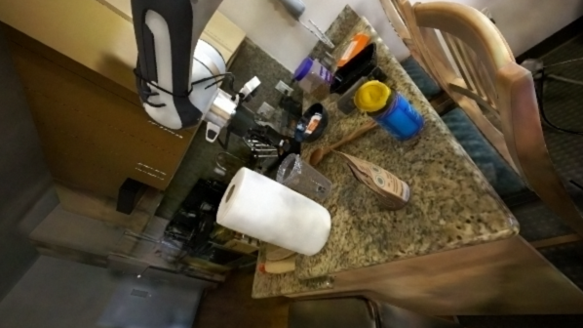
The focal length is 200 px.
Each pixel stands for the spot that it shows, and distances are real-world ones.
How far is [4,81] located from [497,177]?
2.495 m

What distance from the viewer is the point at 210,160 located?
6.712 feet

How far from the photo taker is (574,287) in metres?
0.539

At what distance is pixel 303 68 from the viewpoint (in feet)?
2.903

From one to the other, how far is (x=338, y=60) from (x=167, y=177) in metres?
1.712

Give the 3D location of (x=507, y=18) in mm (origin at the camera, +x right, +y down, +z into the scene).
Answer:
(1121, -761, 1063)

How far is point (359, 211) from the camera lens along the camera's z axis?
1.655ft

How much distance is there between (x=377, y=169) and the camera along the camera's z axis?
0.396m

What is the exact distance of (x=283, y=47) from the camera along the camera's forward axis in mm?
1221

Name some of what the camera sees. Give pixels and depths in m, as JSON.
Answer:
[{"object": "blue can", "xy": [408, 126], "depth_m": 0.453}, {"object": "clear cup", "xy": [300, 172], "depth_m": 0.544}, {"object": "wooden chair", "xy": [493, 61], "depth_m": 0.344}, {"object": "white paper towel roll", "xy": [245, 207], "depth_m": 0.440}, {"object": "wooden spoon", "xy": [318, 157], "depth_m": 0.758}, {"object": "yellow rubber duck", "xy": [365, 101], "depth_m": 0.426}]

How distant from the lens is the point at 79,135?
1449 millimetres

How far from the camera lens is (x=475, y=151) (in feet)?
2.210

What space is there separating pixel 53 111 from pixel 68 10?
107.3cm

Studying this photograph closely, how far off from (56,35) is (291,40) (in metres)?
1.050

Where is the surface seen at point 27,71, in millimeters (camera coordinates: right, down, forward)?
(-1530, -536, 1085)

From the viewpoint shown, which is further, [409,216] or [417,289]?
[417,289]

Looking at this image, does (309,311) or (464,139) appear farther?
(309,311)

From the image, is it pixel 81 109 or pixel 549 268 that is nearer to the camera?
pixel 549 268
